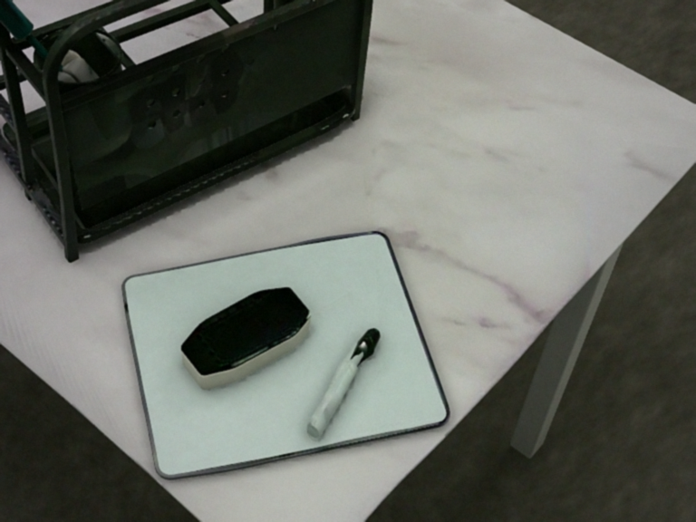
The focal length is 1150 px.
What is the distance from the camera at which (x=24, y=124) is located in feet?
3.453

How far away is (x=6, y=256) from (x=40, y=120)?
166mm

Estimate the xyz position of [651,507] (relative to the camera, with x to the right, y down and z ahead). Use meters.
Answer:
(0.463, 0.377, 1.751)

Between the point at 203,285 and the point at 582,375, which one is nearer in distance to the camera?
the point at 203,285

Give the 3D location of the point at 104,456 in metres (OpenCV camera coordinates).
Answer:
(-0.369, 0.296, 1.741)

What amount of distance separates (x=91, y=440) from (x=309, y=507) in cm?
89.7

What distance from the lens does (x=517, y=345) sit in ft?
3.463

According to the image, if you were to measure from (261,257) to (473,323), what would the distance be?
8.26 inches

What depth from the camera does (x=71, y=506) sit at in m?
1.686

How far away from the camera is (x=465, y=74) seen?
1.286m

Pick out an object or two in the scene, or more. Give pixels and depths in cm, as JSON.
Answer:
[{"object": "teal handled utensil", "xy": [24, 31], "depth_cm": 94.2}, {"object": "dark green dish rack", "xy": [235, 108], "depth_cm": 109.3}, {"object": "whiteboard eraser", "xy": [269, 334], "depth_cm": 100.5}, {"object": "whiteboard marker", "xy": [342, 376], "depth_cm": 99.4}]

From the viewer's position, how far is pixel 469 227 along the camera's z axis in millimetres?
1143

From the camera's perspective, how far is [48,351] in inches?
39.99

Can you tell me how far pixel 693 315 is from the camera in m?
1.993

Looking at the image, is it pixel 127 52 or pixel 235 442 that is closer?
pixel 235 442

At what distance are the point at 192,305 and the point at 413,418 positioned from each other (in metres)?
0.228

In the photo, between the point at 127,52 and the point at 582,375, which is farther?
the point at 582,375

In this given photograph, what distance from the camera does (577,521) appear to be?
1728mm
